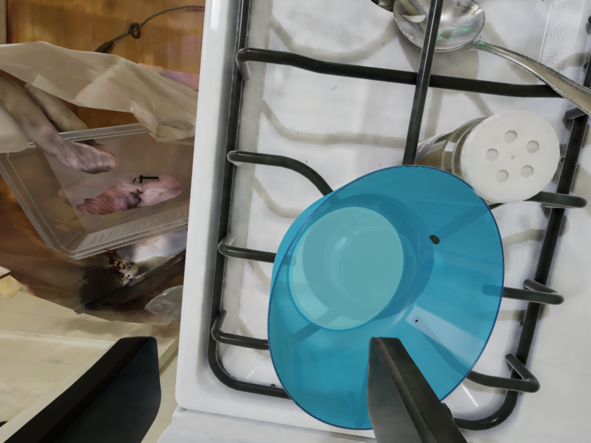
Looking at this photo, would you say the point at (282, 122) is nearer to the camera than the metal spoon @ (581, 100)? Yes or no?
No.
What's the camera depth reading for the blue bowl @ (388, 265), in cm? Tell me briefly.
Roughly 16.7cm.
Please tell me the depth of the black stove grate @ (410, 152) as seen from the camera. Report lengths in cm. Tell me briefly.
About 15.2cm.
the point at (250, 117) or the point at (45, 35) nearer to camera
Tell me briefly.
The point at (250, 117), it seems.
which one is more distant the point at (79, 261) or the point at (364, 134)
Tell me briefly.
The point at (79, 261) is further away.
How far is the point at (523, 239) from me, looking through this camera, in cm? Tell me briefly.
The camera is 19.2cm from the point at (523, 239).
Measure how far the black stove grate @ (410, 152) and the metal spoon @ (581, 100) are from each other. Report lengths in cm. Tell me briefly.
It's about 8.6cm.
